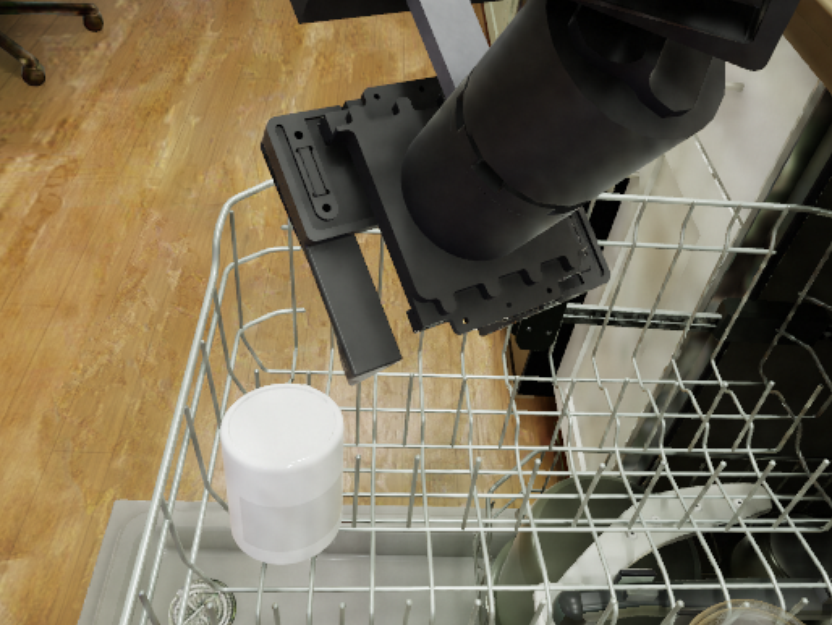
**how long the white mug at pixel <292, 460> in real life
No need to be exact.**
5 inches

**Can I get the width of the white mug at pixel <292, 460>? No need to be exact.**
3 inches

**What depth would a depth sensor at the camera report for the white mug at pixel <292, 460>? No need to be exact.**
18 inches

